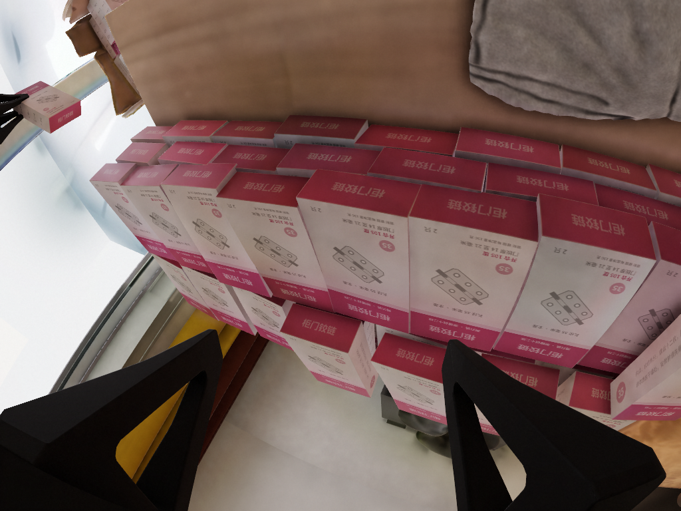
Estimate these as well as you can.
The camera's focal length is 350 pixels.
**Left or right of the claw is point (463, 132)? Answer in a sentence.**
To grasp point (463, 132), the jaws have to slide right.

**to get to point (586, 373), which way does the gripper go and how far on each axis
(Unit: m) Answer in a sentence.**
Expressed in the hand's own frame, the displacement to point (586, 373) is 0.186 m right, 0.092 m down and 0.066 m forward.

**does point (550, 156) fall within 0.07 m of gripper tips
Write 1 for yes and 0 for no.**
0

**I need the approach-axis distance from the fingertips to point (463, 132). (Unit: m) Answer in a sentence.**
The fingertips would draw even with point (463, 132) after a forward move of 0.133 m.

